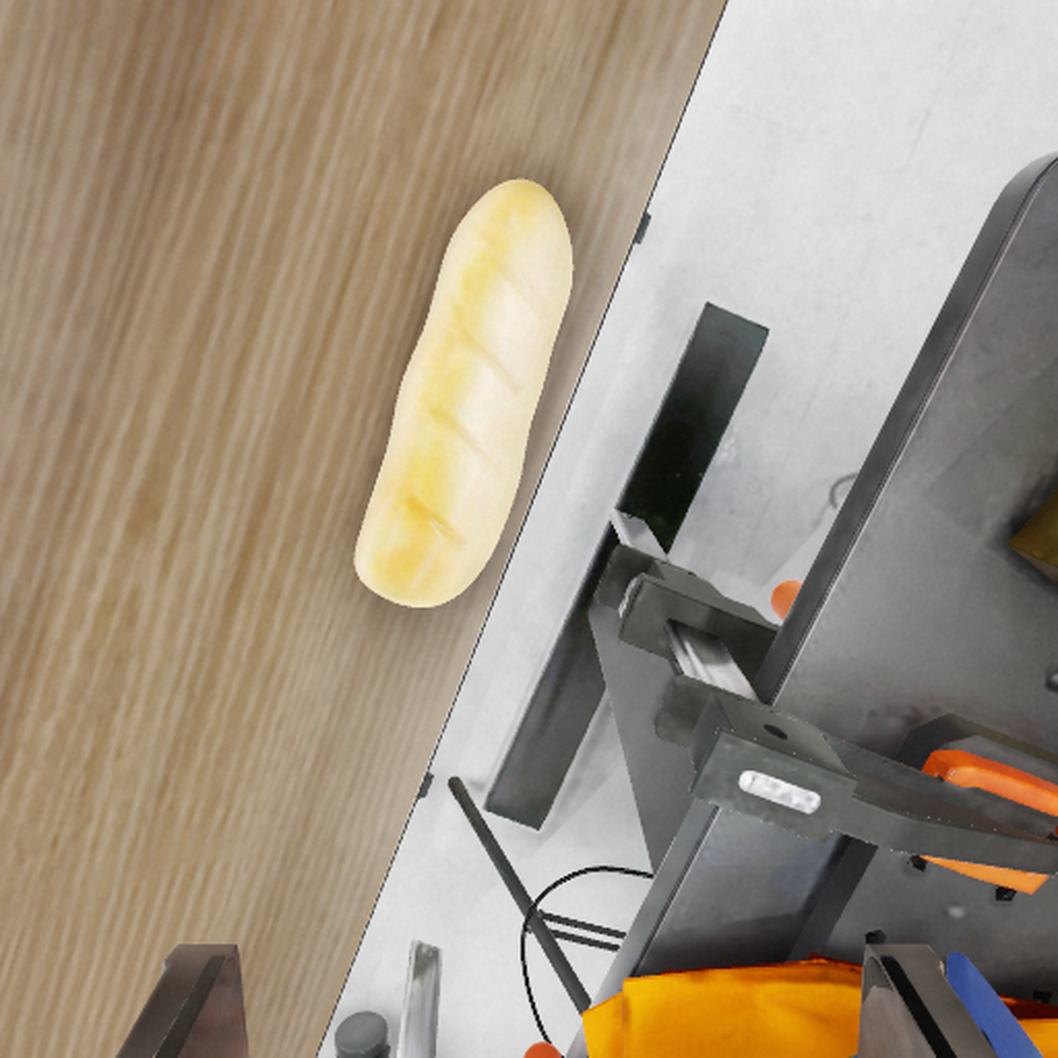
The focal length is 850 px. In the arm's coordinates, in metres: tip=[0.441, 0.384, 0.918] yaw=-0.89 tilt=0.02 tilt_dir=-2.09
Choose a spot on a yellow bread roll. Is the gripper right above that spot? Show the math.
Yellow bread roll: pixel (470, 443)
Spot straight below the gripper: (525, 401)
Gap right in the picture ≈ -0.014 m
Gap up in the picture ≈ 0.048 m (measured in the arm's xy plane; from this camera angle, the point appears below the landing spot)
Picture right, in the arm's axes = (cos(yaw), sin(yaw)) = (cos(-0.89), sin(-0.89)) = (0.629, -0.777)
Picture up, in the arm's axes = (-sin(yaw), cos(yaw)) = (0.777, 0.629)
Move = gap right × picture right + gap up × picture up = -0.014 × (0.629, -0.777) + 0.048 × (0.777, 0.629) = (0.028, 0.041) m
Target = tip + move = (0.441, 0.384) + (0.028, 0.041) = (0.469, 0.425) m
Length of the move = √(0.028² + 0.041²) = 0.050 m
Lined up (within 0.02 m)? 0.050 ≥ 0.02, so no
